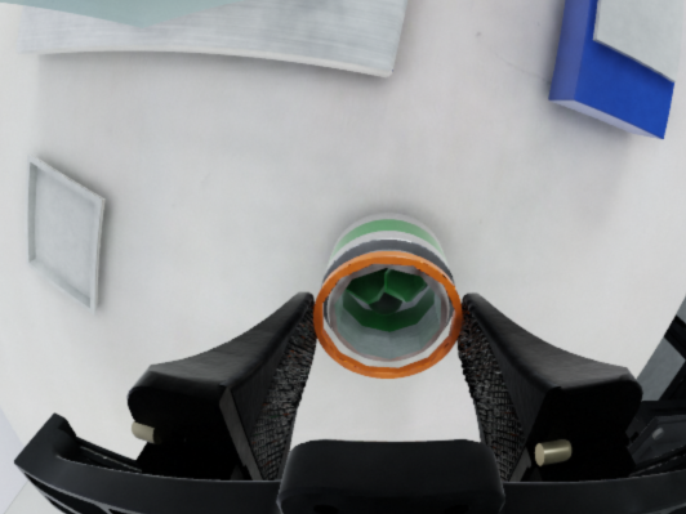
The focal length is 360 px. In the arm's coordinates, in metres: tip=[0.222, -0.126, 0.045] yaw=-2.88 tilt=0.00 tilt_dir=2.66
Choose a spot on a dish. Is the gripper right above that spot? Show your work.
Dish: pixel (52, 224)
Where the gripper would land: (387, 292)
Error right in the image ≈ -0.208 m
Error up in the image ≈ 0.019 m
Image right, in the arm's axes = (cos(yaw), sin(yaw)) = (cos(-2.88), sin(-2.88)) = (-0.966, -0.259)
Image up, in the arm's axes = (-sin(yaw), cos(yaw)) = (0.259, -0.966)
Move = error right * image right + error up * image up = -0.208 * (-0.966, -0.259) + 0.019 * (0.259, -0.966) = (0.206, 0.036) m
Target = tip + move = (0.222, -0.126) + (0.206, 0.036) = (0.428, -0.090) m
Distance to move = sqrt(0.206^2 + 0.036^2) = 0.209 m
Lined up (within 0.02 m)? 0.209 >= 0.02, so no
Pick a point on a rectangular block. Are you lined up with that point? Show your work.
Rectangular block: pixel (615, 72)
Where the gripper would land: (387, 292)
Error right in the image ≈ 0.091 m
Error up in the image ≈ 0.091 m
Image right, in the arm's axes = (cos(yaw), sin(yaw)) = (cos(-2.88), sin(-2.88)) = (-0.966, -0.259)
Image up, in the arm's axes = (-sin(yaw), cos(yaw)) = (0.259, -0.966)
Move = error right * image right + error up * image up = 0.091 * (-0.966, -0.259) + 0.091 * (0.259, -0.966) = (-0.064, -0.111) m
Target = tip + move = (0.222, -0.126) + (-0.064, -0.111) = (0.158, -0.237) m
Distance to move = sqrt((-0.064)^2 + (-0.111)^2) = 0.128 m
Lined up (within 0.02 m)? 0.128 >= 0.02, so no
